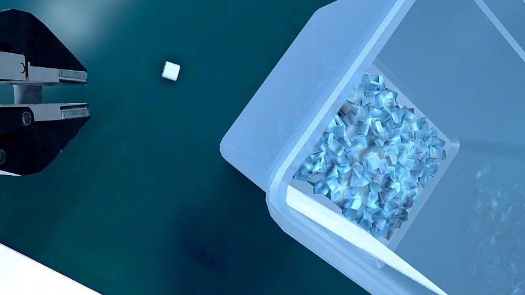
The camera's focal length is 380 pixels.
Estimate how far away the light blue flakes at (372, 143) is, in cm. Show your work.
Physical span ~ 3.4 cm
Edge pixels: (357, 160), (386, 129)
Span in the image = sqrt((386 - 357)**2 + (160 - 129)**2) = 42 px
Distance from the camera = focal length * physical span / span in the image = 380 * 3.4 / 42 = 30.8 cm
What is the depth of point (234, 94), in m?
0.273
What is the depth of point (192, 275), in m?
0.276
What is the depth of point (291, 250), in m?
0.299
